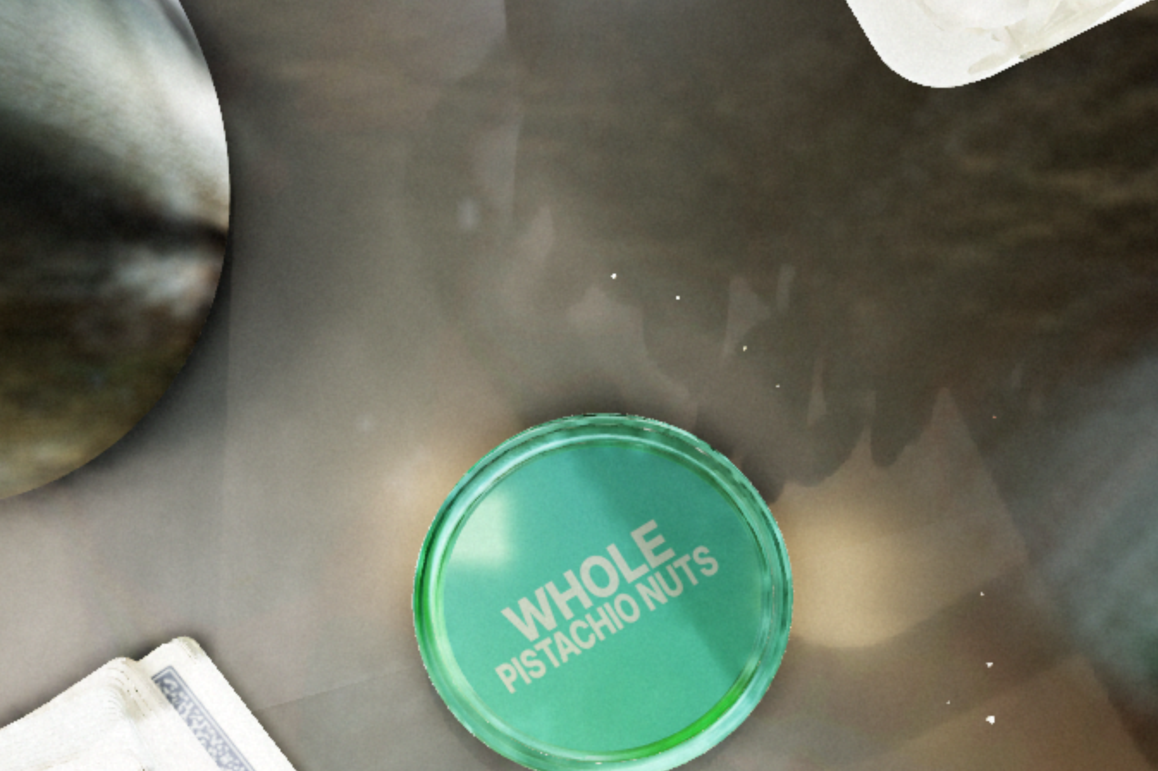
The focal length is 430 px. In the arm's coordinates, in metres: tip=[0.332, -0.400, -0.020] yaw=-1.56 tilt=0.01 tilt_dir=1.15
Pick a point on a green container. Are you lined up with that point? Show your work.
Green container: pixel (544, 579)
Going straight down, the gripper lands at: (576, 648)
Gap right in the image ≈ -0.007 m
Gap up in the image ≈ 0.017 m
Image right, in the arm's axes = (cos(yaw), sin(yaw)) = (cos(-1.56), sin(-1.56)) = (0.011, -1.000)
Image up, in the arm's axes = (-sin(yaw), cos(yaw)) = (1.000, 0.011)
Move = gap right × image right + gap up × image up = -0.007 × (0.011, -1.000) + 0.017 × (1.000, 0.011) = (0.017, 0.007) m
New position = tip + move = (0.332, -0.400) + (0.017, 0.007) = (0.349, -0.393) m
Length of the move = √(0.017² + 0.007²) = 0.018 m
Lined up (within 0.02 m)? 0.018 < 0.02, so yes
